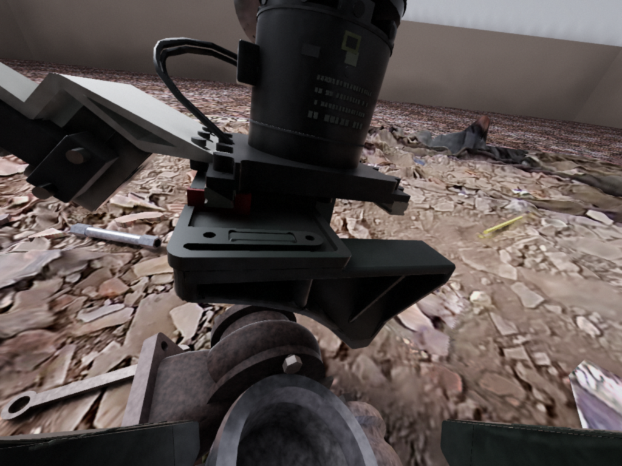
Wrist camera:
Q: the short grey metal pipe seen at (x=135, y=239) relative to the jaws, all three axes please
(Unit: cm) Tell me briefly.
A: Head 25.8 cm left, 3.8 cm up and 24.9 cm forward.
Q: Would a 6 cm advance of the TCP along its approach vector fall short of the small grey wrench? Write 1 for yes and 0 for no.
A: 1
Q: How far do the fingertips need to slide left or right to match up with the small grey wrench? (Unit: cm) Tell me briefly.
A: Best guess: 20.6 cm left.
Q: Determine the axial distance between the fingertips and pixel (x=168, y=404). (Unit: cm) Tell me briefly.
A: About 4.5 cm.
Q: L/R offset to pixel (x=168, y=404) from the tips? (Unit: cm) Tell me briefly.
A: My estimate is 8.4 cm left.
Q: Could you estimate how far pixel (x=583, y=408) is from the fingertips of the gripper? (Unit: cm) Tell me briefly.
A: Around 28.8 cm, I'd say.
Q: How far laterally do the gripper fingers have to travel to be aligned with pixel (x=60, y=379)? (Unit: cm) Tell me briefly.
A: Looks like 21.1 cm left.
